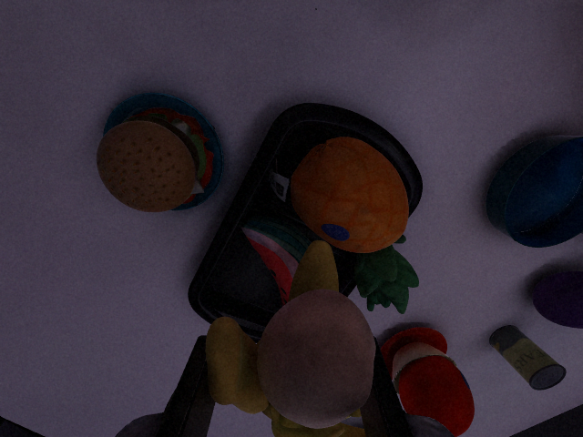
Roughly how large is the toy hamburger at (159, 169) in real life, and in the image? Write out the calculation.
True size ≈ 7.0 cm
Endpoints: (136, 114), (175, 207)
Apparent size = sqrt((175 - 136)^2 + (207 - 114)^2) = 101 px
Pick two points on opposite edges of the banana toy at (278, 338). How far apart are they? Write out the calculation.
True size ≈ 5.3 cm
Endpoints: (205, 338), (374, 338)
Apparent size = 374 - 205 = 169 px
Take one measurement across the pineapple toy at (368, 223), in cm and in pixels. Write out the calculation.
True size ≈ 6.6 cm
Endpoints: (336, 247), (407, 195)
Apparent size = sqrt((407 - 336)^2 + (247 - 195)^2) = 88 px
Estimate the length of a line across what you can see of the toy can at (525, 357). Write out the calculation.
True size ≈ 4.1 cm
Endpoints: (514, 369), (537, 346)
Apparent size = sqrt((537 - 514)^2 + (369 - 346)^2) = 33 px
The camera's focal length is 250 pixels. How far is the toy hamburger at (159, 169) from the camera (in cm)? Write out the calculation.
Depth = focal length * true size / apparent size = 250 * 7.0 / 101 = 17.3 cm
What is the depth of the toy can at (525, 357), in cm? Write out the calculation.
Depth = focal length * true size / apparent size = 250 * 4.1 / 33 = 31.1 cm
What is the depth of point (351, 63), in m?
0.214
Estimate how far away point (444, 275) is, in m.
0.310
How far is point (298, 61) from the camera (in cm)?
21.0
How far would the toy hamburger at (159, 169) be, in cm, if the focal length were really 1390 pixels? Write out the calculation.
Depth = focal length * true size / apparent size = 1390 * 7.0 / 101 = 96.3 cm
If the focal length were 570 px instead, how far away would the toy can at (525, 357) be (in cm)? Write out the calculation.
Depth = focal length * true size / apparent size = 570 * 4.1 / 33 = 70.8 cm
